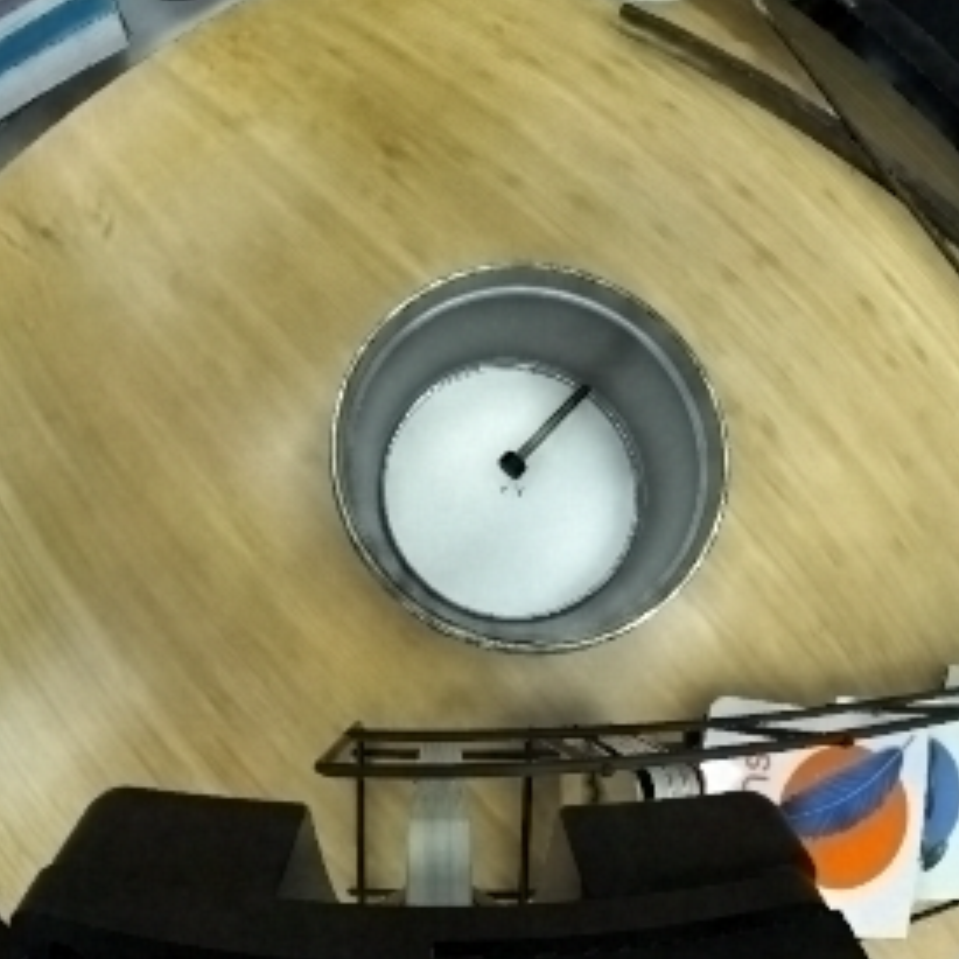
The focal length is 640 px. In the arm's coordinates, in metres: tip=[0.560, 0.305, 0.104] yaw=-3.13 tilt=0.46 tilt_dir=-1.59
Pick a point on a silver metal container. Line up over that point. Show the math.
Silver metal container: at (519, 589)
Going straight down, the gripper lands at: (437, 871)
Error right in the picture ~ 0.030 m
Error up in the picture ~ 0.083 m
Picture right, in the arm's axes = (cos(yaw), sin(yaw)) = (cos(-3.13), sin(-3.13)) = (-1.000, -0.012)
Picture up, in the arm's axes = (-sin(yaw), cos(yaw)) = (0.012, -1.000)
Move = error right * picture right + error up * picture up = 0.030 * (-1.000, -0.012) + 0.083 * (0.012, -1.000) = (-0.029, -0.083) m
New position = tip + move = (0.560, 0.305) + (-0.029, -0.083) = (0.531, 0.222) m
Distance to move = sqrt((-0.029)**2 + (-0.083)**2) = 0.088 m
Lined up before moving (within 0.02 m)? 0.088 >= 0.02, so no
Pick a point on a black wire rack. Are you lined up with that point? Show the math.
Black wire rack: at (530, 768)
Going straight down, the gripper lands at: (437, 871)
Error right in the picture ~ 0.020 m
Error up in the picture ~ 0.037 m
Picture right, in the arm's axes = (cos(yaw), sin(yaw)) = (cos(-3.13), sin(-3.13)) = (-1.000, -0.012)
Picture up, in the arm's axes = (-sin(yaw), cos(yaw)) = (0.012, -1.000)
Move = error right * picture right + error up * picture up = 0.020 * (-1.000, -0.012) + 0.037 * (0.012, -1.000) = (-0.020, -0.037) m
New position = tip + move = (0.560, 0.305) + (-0.020, -0.037) = (0.540, 0.268) m
Distance to move = sqrt((-0.020)**2 + (-0.037)**2) = 0.042 m
Lined up (within 0.02 m)? 0.042 >= 0.02, so no
